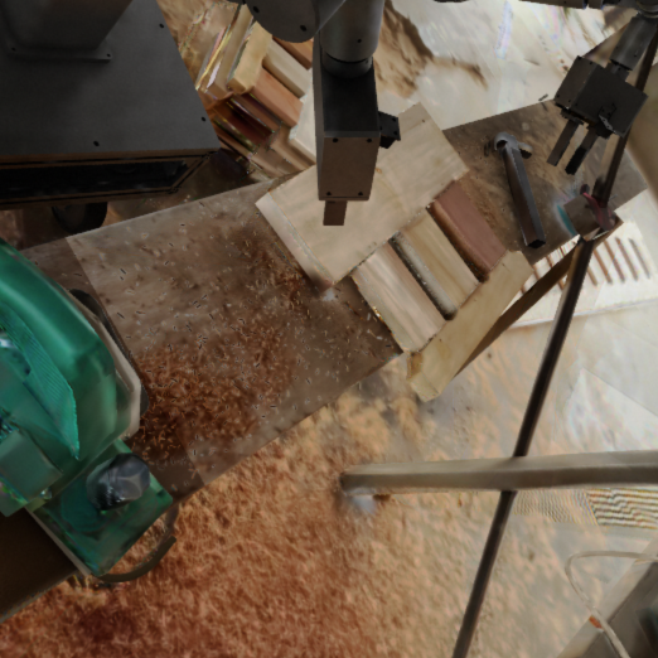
### Camera-to-point (x=290, y=255) range (feet)? Leave out the unit.
3.5

### distance from the wooden slatted panel located at (x=426, y=155) to the green electric planer located at (x=24, y=393) (feet)? Leave out the unit.
2.8

### Tell me the distance from the viewpoint to the bar clamp located at (x=589, y=221). [feet] Leave out the unit.
5.2

### how far point (x=299, y=419) from the bar clamp located at (x=589, y=221)
[feet] Leave out the unit.
2.9

